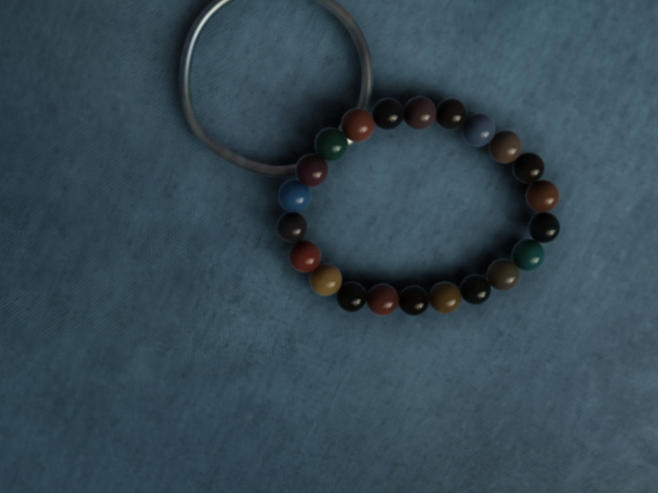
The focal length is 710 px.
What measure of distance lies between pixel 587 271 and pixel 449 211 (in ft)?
0.133

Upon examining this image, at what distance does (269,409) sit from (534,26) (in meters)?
0.124

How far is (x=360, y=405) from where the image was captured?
192mm

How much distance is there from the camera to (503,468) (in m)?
0.193

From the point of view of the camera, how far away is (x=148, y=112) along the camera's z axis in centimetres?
18.6

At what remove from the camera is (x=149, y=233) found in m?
0.189

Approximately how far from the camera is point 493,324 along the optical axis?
0.620 ft

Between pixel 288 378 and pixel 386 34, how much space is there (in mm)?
95

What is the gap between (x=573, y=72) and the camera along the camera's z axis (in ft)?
0.595

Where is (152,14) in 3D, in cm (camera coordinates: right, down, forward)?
(-4.6, -6.0, 18.3)

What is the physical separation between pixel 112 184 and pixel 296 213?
5.0 centimetres

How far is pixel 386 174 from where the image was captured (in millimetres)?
186

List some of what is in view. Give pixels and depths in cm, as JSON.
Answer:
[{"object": "thin bangle", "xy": [206, 138], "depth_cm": 18.2}, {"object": "multicolour bead bracelet", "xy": [441, 294], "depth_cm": 18.0}]

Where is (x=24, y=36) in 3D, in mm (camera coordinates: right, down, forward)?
(-79, -55, 185)

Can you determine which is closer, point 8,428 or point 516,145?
point 516,145

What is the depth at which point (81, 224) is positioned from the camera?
0.622 feet
